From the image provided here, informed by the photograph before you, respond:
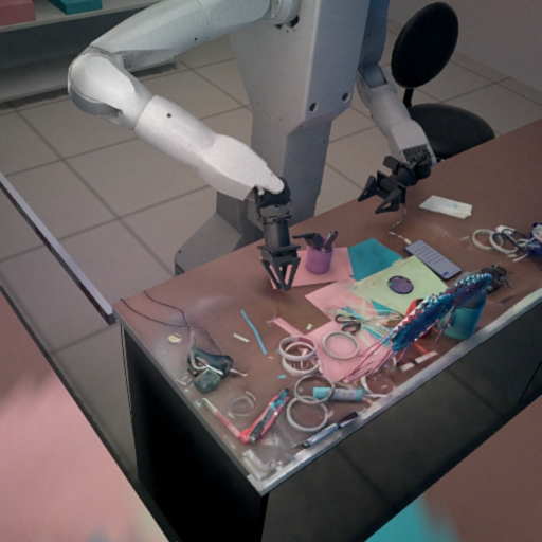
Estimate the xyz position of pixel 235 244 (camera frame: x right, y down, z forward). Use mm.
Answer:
(-126, -96, 2258)

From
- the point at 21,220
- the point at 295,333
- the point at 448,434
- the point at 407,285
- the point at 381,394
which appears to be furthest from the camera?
the point at 21,220

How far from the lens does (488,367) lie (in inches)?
96.32

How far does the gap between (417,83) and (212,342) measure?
204.1cm

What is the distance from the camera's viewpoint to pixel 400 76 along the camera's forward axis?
9.653ft

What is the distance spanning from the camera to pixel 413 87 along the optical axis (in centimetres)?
305.4

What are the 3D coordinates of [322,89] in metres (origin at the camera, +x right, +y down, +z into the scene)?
(0.135, -0.477, 1.667)

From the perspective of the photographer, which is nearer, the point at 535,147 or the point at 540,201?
the point at 540,201

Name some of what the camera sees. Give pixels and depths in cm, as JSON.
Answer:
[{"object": "smartphone", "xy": [432, 263], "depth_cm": 178.7}, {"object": "paper sheets", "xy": [359, 254], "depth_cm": 179.9}, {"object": "dark glue gun", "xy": [210, 379], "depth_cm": 139.5}]

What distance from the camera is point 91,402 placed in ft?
7.336

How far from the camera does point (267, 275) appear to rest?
1701 mm

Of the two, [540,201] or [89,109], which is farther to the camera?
[540,201]

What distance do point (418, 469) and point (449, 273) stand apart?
0.773m

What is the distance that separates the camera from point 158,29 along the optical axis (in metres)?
1.355

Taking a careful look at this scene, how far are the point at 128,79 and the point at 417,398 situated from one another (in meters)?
1.620

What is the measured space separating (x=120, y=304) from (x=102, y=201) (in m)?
1.651

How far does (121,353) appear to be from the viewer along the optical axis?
241.4 centimetres

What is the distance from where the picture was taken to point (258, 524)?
53.02 inches
